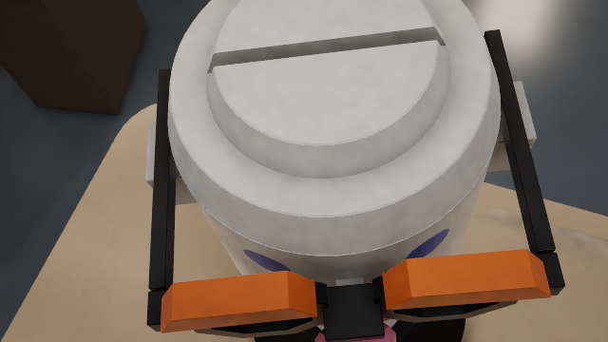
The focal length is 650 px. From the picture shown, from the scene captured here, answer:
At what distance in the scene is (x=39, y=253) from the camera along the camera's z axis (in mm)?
1353

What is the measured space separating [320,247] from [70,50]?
1.24m

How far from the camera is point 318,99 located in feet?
0.44

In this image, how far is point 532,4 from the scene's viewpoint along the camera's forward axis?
4.947ft

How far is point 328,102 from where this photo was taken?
0.13 meters

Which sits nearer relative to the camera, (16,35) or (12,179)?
(16,35)

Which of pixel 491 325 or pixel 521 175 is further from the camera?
pixel 491 325

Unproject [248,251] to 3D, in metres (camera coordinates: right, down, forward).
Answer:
(-0.013, 0.019, 0.154)

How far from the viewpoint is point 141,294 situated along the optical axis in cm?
33.1

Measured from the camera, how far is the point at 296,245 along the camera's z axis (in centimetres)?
13.8

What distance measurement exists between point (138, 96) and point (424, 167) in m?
1.44

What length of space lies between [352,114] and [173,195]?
0.06 metres

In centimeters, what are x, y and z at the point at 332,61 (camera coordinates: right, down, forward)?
(0.6, -2.3, 13.8)

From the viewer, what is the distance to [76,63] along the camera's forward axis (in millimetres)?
1305

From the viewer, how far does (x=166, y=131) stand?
0.17 metres

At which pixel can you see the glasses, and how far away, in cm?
(479, 275), 12.8 cm

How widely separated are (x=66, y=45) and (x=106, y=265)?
1.02 meters

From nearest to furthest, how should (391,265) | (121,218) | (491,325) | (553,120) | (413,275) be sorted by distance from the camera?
(413,275) → (391,265) → (491,325) → (121,218) → (553,120)
